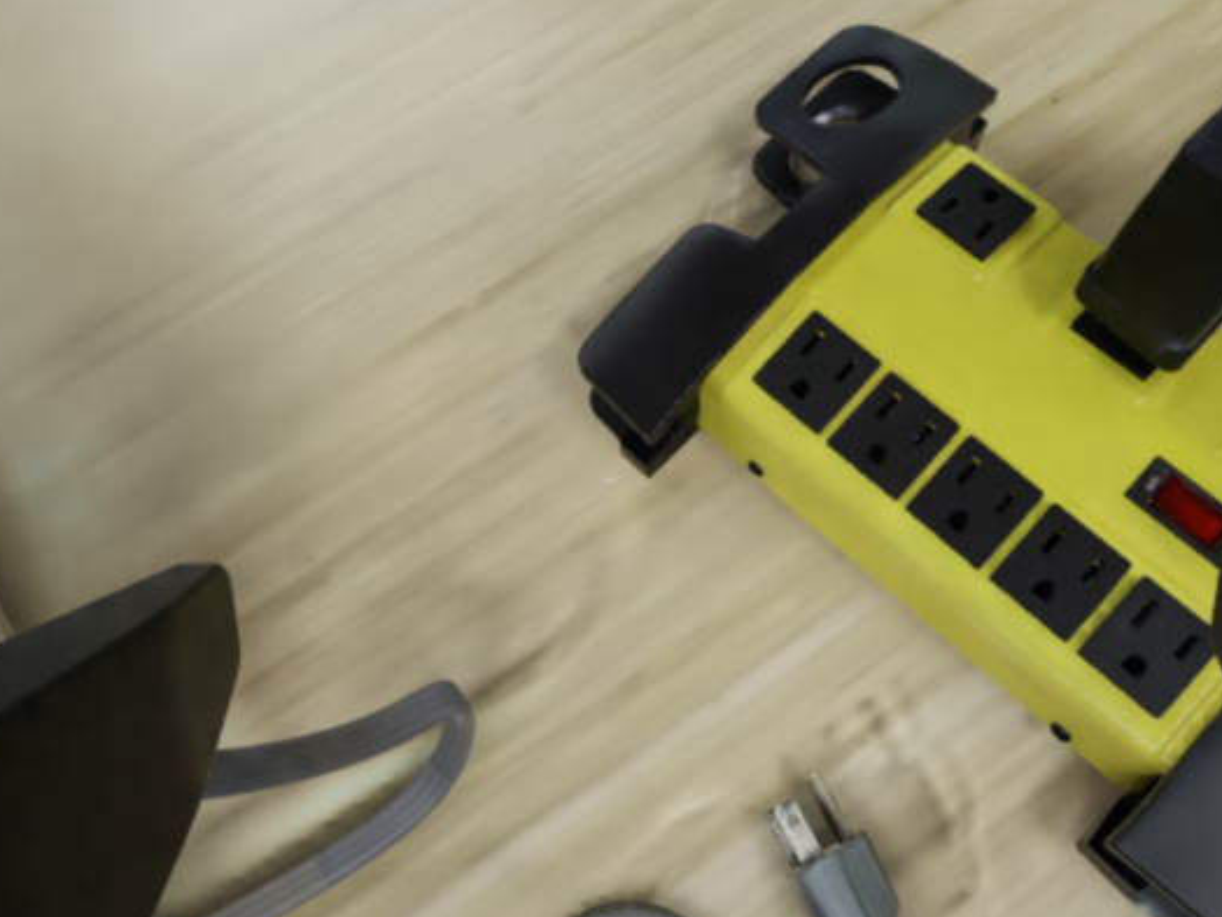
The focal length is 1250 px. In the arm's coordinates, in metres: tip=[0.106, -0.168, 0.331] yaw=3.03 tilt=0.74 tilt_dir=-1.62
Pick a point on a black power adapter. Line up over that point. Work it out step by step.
Black power adapter: at (1206, 232)
Going straight down, the gripper lands at: (720, 827)
Error right in the image ≈ 0.123 m
Error up in the image ≈ 0.129 m
Image right, in the arm's axes = (cos(yaw), sin(yaw)) = (cos(3.03), sin(3.03)) = (-0.994, 0.111)
Image up, in the arm's axes = (-sin(yaw), cos(yaw)) = (-0.111, -0.994)
Move = error right × image right + error up × image up = 0.123 × (-0.994, 0.111) + 0.129 × (-0.111, -0.994) = (-0.137, -0.115) m
Target = tip + move = (0.106, -0.168) + (-0.137, -0.115) = (-0.031, -0.283) m
Distance to move = √((-0.137)² + (-0.115)²) = 0.179 m
Lined up before the move (within 0.02 m)? 0.179 ≥ 0.02, so no
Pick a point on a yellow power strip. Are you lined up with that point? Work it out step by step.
Yellow power strip: at (943, 418)
Going straight down, the gripper lands at: (720, 827)
Error right in the image ≈ 0.066 m
Error up in the image ≈ 0.104 m
Image right, in the arm's axes = (cos(yaw), sin(yaw)) = (cos(3.03), sin(3.03)) = (-0.994, 0.111)
Image up, in the arm's axes = (-sin(yaw), cos(yaw)) = (-0.111, -0.994)
Move = error right × image right + error up × image up = 0.066 × (-0.994, 0.111) + 0.104 × (-0.111, -0.994) = (-0.077, -0.096) m
Target = tip + move = (0.106, -0.168) + (-0.077, -0.096) = (0.029, -0.264) m
Distance to move = √((-0.077)² + (-0.096)²) = 0.123 m
Lined up (within 0.02 m)? 0.123 ≥ 0.02, so no
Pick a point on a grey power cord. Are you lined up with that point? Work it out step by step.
Grey power cord: at (229, 764)
Going straight down, the gripper lands at: (720, 827)
Error right in the image ≈ -0.101 m
Error up in the image ≈ 0.008 m
Image right, in the arm's axes = (cos(yaw), sin(yaw)) = (cos(3.03), sin(3.03)) = (-0.994, 0.111)
Image up, in the arm's axes = (-sin(yaw), cos(yaw)) = (-0.111, -0.994)
Move = error right × image right + error up × image up = -0.101 × (-0.994, 0.111) + 0.008 × (-0.111, -0.994) = (0.100, -0.019) m
Target = tip + move = (0.106, -0.168) + (0.100, -0.019) = (0.206, -0.187) m
Distance to move = √(0.100² + (-0.019)²) = 0.102 m
Lined up (within 0.02 m)? 0.102 ≥ 0.02, so no
